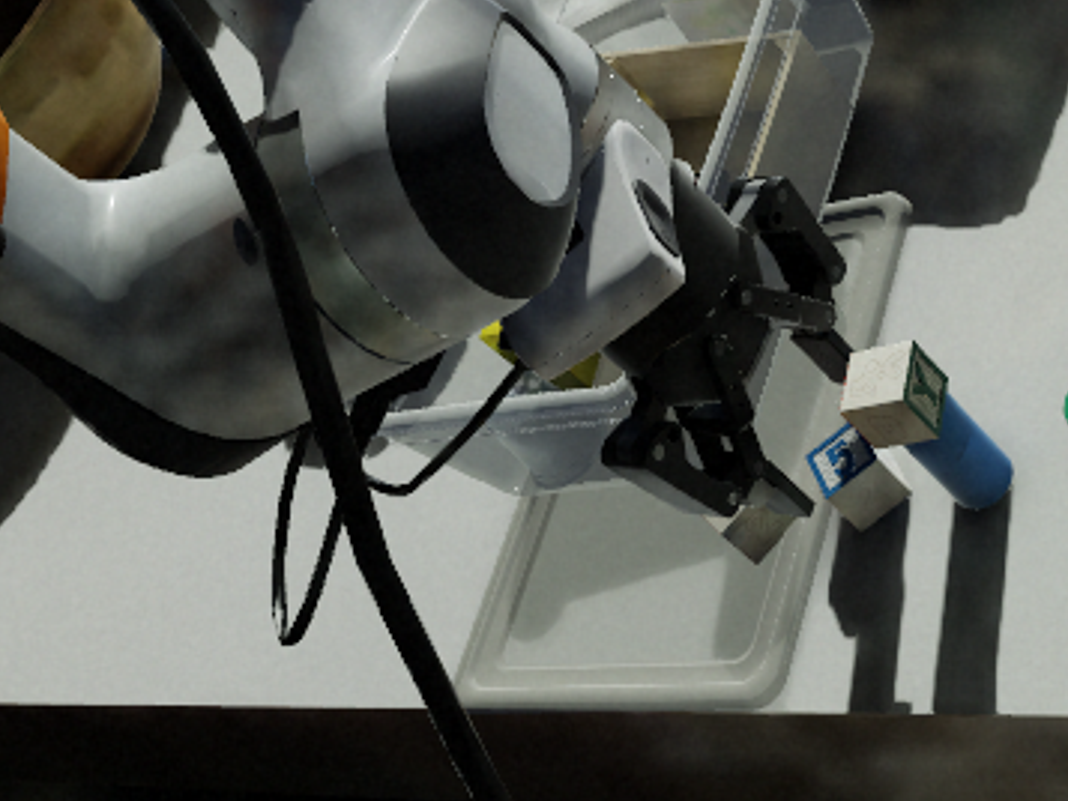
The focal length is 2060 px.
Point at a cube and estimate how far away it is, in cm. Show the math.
Location: (878, 381)
Edge pixels: (844, 394), (945, 394)
Size in pixels = 945 - 844 = 101 px
Real size ≈ 4.2 cm
Depth = focal length × real size / size in pixels = 2060 × 4.2 / 101 = 85.7 cm
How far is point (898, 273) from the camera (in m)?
1.002
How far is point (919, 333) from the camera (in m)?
0.968
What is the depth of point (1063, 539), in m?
0.847
